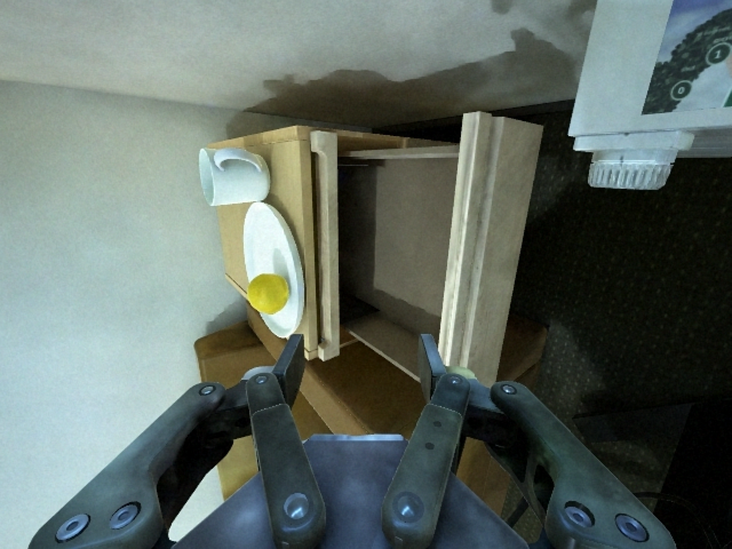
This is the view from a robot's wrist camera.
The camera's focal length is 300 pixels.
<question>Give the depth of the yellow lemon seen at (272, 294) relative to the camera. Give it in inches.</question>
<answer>Approximately 20.2 in</answer>
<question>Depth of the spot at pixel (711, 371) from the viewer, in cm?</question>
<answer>Approximately 66.7 cm</answer>
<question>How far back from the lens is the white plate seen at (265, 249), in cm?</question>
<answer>Approximately 60.9 cm</answer>
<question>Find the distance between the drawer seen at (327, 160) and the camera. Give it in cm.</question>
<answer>Approximately 45.0 cm</answer>
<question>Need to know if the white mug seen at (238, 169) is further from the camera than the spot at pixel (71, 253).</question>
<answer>No</answer>
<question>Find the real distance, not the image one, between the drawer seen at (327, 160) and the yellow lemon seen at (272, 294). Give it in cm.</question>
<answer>Approximately 23.5 cm</answer>
